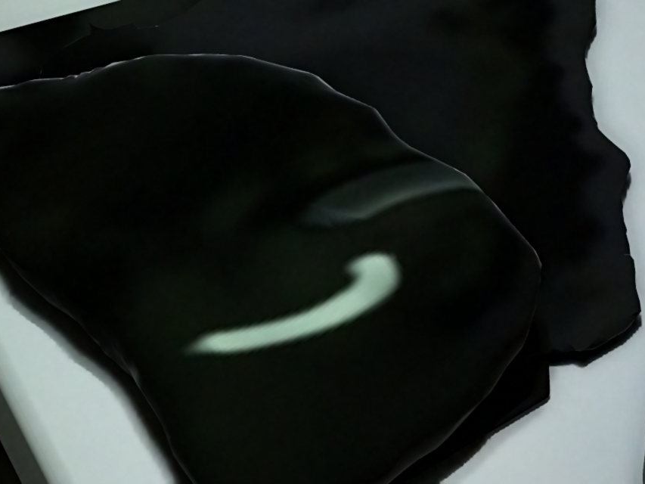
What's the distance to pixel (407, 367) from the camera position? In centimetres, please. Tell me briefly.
Roughly 48.7 centimetres.
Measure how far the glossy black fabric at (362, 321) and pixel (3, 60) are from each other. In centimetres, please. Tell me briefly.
Roughly 11.9 centimetres.
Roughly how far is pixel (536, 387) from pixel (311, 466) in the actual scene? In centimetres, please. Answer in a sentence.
I get 5.5 centimetres.
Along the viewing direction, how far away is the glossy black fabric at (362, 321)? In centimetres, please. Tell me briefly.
Around 48.8 centimetres.
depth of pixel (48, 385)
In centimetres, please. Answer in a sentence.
It's 51.7 centimetres away.
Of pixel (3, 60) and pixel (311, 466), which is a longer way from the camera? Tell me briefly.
Farther: pixel (3, 60)
